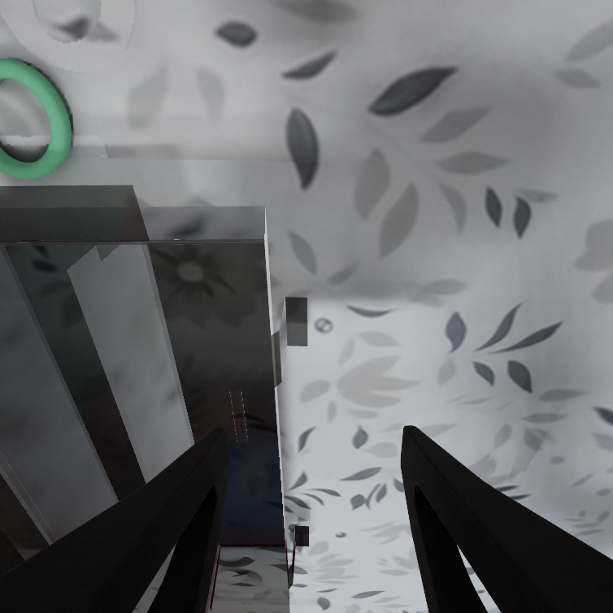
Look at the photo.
what is distance of the green hair tie @ (x=57, y=143) to the camera
A) 0.25 m B) 0.16 m
=> B
What distance separates point (x=339, y=486) from the camera?
A) 0.49 m B) 0.17 m C) 0.10 m D) 0.29 m
=> D
From the camera, how far is point (x=371, y=151)?
A) 0.17 m B) 0.10 m
=> A
When you look at this picture and think about how far things are from the camera, which would you say is nearer, point (x=71, y=120) or point (x=589, y=554)?
A) point (x=589, y=554) B) point (x=71, y=120)
=> A
Please identify which of point (x=359, y=119) and point (x=202, y=546) is nearest the camera.
A) point (x=202, y=546) B) point (x=359, y=119)
=> A
Range to point (x=298, y=133)?
A) 0.31 m B) 0.08 m C) 0.16 m
=> C
How far do you reckon the green hair tie @ (x=57, y=143) is from point (x=589, y=554)?
A) 0.34 m B) 0.61 m C) 0.19 m
=> C
Let me check the distance from point (x=71, y=120) to point (x=371, y=151).
A) 0.22 m B) 0.12 m C) 0.40 m
=> B
